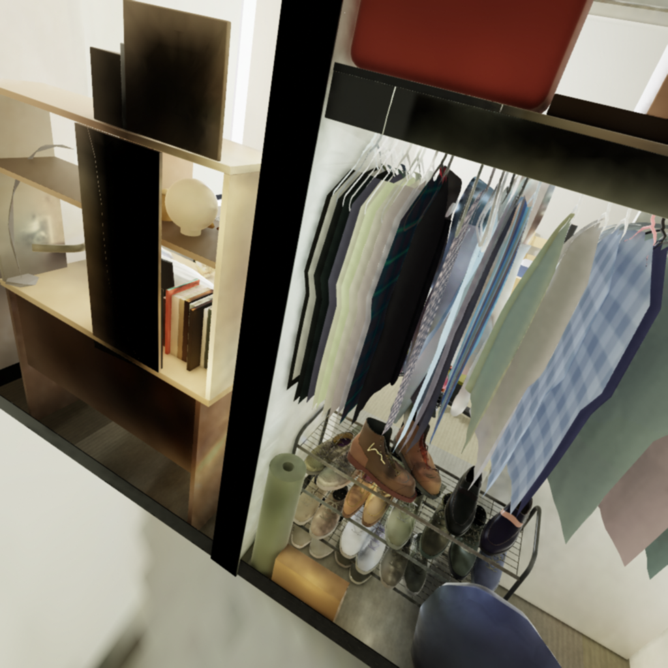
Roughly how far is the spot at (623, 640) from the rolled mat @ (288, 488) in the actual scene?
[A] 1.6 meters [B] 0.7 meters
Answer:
[A]
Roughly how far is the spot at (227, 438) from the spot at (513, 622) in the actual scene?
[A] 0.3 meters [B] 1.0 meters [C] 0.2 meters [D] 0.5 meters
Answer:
[B]
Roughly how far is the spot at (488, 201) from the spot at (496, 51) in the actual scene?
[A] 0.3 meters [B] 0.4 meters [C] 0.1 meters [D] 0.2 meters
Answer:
[B]
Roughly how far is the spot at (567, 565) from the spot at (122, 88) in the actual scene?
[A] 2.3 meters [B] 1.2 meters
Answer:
[A]
